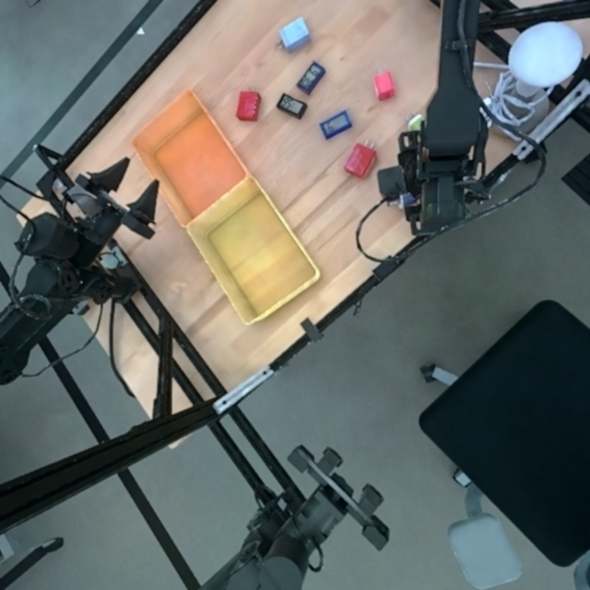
* **the orange bin at (183, 146) depth value:** 90 cm
* **measured depth of the yellow bin at (264, 256):** 84 cm
* **the dark blue digital timer at (318, 74) distance to camera:** 81 cm
* **distance from camera to the spot at pixel (105, 383):** 192 cm
* **distance from the orange bin at (183, 146) to the yellow bin at (264, 256):** 33 cm
